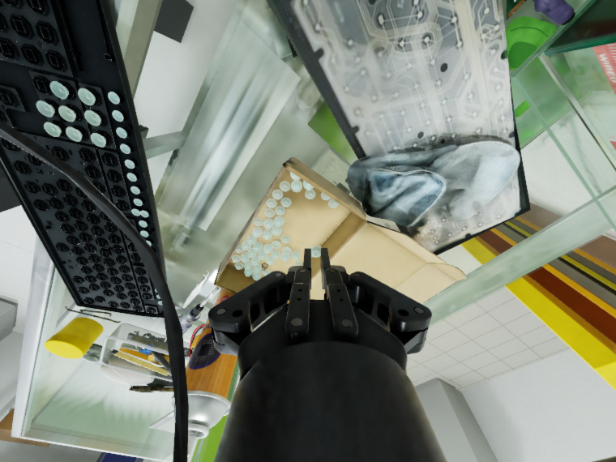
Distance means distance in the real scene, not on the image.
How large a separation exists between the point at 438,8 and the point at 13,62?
0.375 meters

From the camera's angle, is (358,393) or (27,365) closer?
(358,393)

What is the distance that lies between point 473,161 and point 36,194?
51.2 centimetres

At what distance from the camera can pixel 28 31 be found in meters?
0.178

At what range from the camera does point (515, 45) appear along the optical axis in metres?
0.187

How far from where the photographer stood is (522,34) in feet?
0.600

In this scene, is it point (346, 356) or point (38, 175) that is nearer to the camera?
point (346, 356)

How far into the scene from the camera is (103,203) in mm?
107

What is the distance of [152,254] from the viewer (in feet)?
0.392

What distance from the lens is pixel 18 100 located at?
20.5cm

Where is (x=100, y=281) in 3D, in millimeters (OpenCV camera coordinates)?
(-329, 80, 334)

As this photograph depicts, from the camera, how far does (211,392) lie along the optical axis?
216 mm

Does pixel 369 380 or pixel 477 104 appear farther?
pixel 477 104

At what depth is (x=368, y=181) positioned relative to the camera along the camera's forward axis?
9.39 inches

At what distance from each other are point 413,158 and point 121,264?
1.394 feet

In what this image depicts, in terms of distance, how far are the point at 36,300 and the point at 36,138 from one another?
1.071 ft

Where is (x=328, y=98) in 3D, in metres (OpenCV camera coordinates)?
(0.021, -0.132, 0.207)
